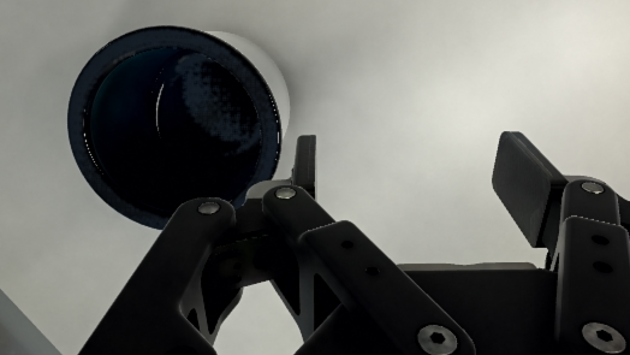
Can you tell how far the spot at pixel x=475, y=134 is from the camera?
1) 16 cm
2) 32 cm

2

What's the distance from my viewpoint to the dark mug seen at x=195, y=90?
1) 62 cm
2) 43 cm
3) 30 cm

3

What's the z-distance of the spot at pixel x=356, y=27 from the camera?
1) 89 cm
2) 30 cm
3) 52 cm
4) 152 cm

2

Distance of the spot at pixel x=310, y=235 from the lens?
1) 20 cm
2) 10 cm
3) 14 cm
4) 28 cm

2

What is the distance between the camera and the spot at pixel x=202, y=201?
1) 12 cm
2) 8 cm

1

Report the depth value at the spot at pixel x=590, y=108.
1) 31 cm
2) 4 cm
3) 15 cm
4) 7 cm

1

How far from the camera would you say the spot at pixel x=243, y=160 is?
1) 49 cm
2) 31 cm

2

